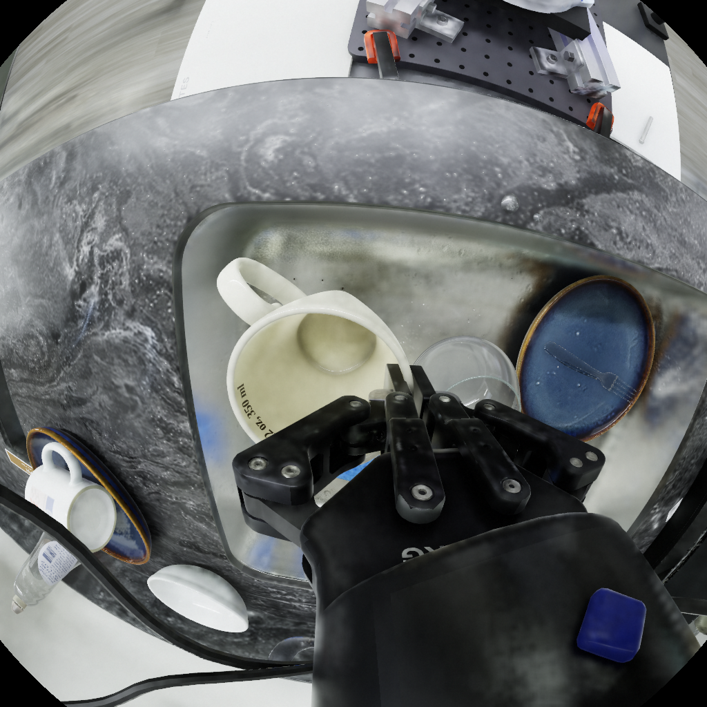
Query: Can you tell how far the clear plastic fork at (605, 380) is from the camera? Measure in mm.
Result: Roughly 312 mm.
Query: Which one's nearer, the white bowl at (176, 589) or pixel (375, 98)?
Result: Pixel (375, 98).
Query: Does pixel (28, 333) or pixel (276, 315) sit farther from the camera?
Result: Pixel (28, 333).
